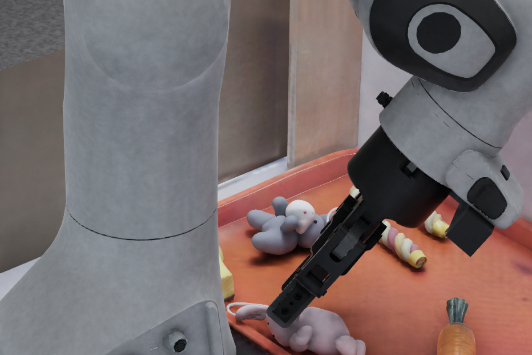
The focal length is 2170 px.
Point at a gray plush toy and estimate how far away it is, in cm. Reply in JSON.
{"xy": [280, 229], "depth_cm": 182.3}
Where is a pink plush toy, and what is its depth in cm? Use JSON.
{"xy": [326, 331], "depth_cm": 170.2}
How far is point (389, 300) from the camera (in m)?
1.785
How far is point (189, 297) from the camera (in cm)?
157.0
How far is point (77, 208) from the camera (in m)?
1.549
